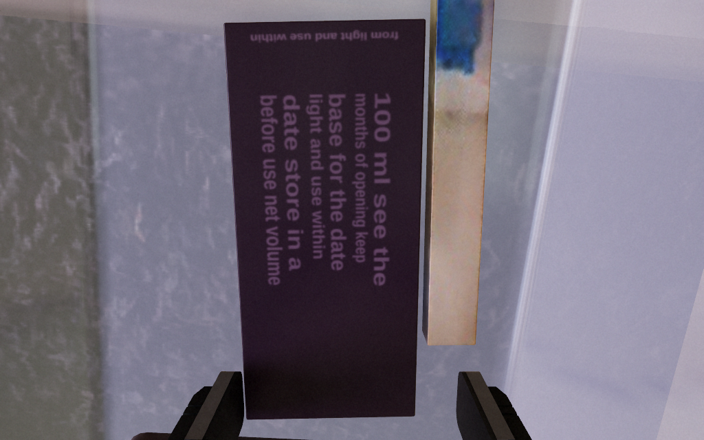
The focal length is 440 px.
### Is the gap between the camera and pixel <452, 330> smaller than 15 inches?
yes

### Roughly how far is pixel <316, 60> from the dark purple box at <331, 94> in the actual scene? Give it in inches.
approximately 0.4 inches

### How far is the dark purple box at <331, 94> from me, looking through this camera? Give it in inches.
approximately 5.5 inches

### What is the distance between the camera and the long thin wooden block at <460, 20>? Give it in inches.
approximately 5.3 inches

